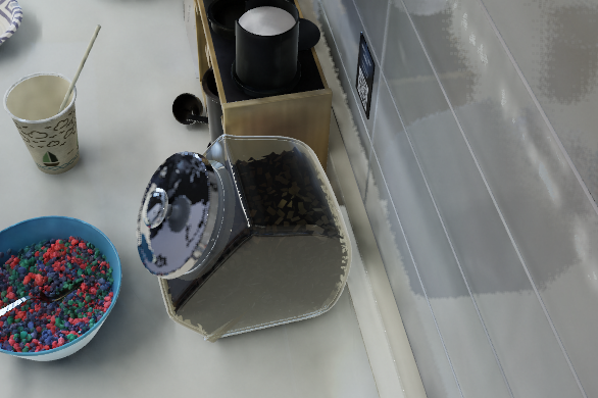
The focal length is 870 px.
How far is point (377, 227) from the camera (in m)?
0.896
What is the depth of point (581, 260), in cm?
45.0
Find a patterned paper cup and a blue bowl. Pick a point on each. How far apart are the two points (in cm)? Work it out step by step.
Patterned paper cup: pixel (42, 141), depth ≈ 106.9 cm
Blue bowl: pixel (2, 243), depth ≈ 98.9 cm
Difference across the image ≈ 11.7 cm
Depth difference = 106.9 - 98.9 = 8.0 cm
Total distance = sqrt(difference across the image^2 + depth difference^2) = sqrt(11.7^2 + 8.0^2) = 14.2 cm
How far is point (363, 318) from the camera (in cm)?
92.6
